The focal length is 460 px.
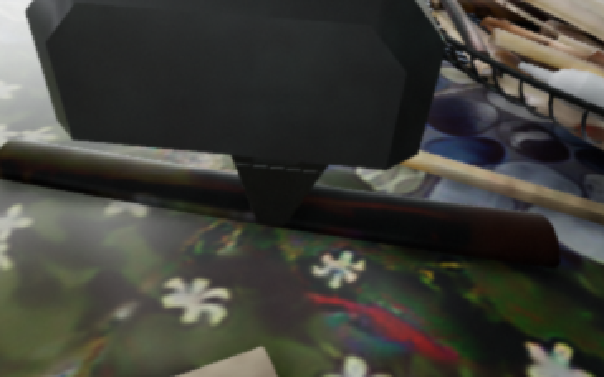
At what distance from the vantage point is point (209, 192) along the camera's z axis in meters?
0.19

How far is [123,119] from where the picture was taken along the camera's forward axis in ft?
0.23

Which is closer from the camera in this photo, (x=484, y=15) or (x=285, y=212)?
(x=285, y=212)

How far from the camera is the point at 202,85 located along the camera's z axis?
65mm

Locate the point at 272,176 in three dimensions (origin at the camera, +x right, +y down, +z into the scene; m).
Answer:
(-0.010, -0.004, 0.145)

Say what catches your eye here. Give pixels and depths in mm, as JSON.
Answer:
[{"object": "black wire basket", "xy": [588, 106], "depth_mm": 163}, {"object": "dark bamboo strip", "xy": [346, 209], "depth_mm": 189}]

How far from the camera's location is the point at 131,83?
6.6cm

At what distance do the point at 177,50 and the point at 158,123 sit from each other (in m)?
0.01

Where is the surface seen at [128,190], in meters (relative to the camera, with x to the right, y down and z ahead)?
(-0.072, 0.001, 0.184)

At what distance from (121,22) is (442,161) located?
19.4cm

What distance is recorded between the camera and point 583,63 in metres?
0.27

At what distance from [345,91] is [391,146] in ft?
0.04

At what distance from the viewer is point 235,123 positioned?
0.07 m

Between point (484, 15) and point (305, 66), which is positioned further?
point (484, 15)

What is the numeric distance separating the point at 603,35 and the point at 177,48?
11.98 inches

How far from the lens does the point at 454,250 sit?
0.19 m

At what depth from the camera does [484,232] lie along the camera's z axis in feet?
0.62

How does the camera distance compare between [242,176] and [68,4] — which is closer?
[68,4]
